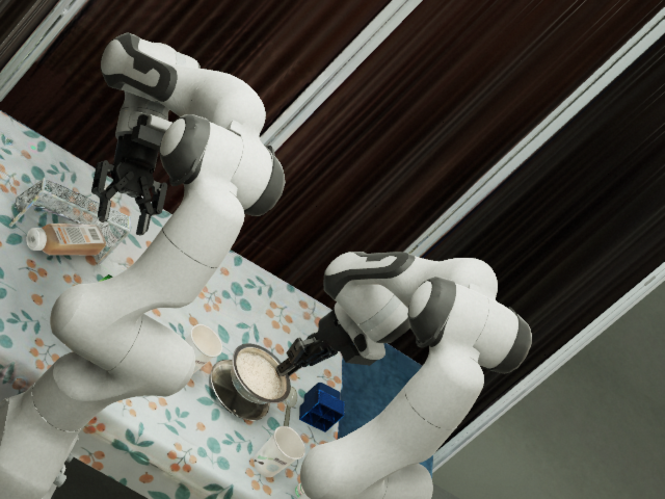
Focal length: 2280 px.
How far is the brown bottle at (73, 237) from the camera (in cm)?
425.6
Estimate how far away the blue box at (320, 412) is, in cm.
435.7
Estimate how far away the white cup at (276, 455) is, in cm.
430.7
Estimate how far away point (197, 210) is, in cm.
360.3
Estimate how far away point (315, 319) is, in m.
4.646
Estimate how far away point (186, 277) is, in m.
3.619
